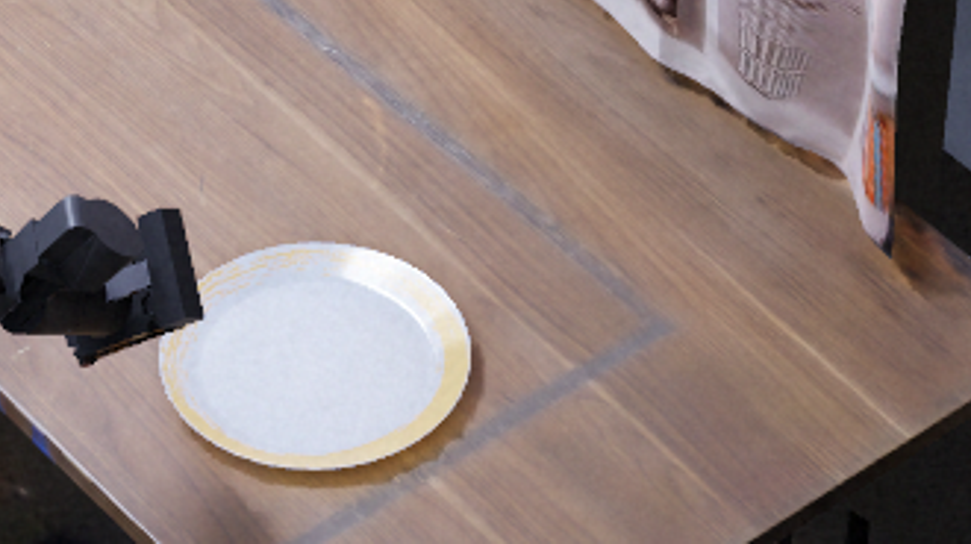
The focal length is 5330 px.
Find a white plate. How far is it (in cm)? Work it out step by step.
Position in the image: (339, 348)
Edges: (158, 357), (470, 357)
Apparent size = 470 - 158 = 312 px
Actual size ≈ 26.0 cm
Distance from the camera = focal length × actual size / apparent size = 5330 × 26.0 / 312 = 444.2 cm
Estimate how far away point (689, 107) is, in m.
4.735
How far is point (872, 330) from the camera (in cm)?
454.4
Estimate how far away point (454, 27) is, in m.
4.797
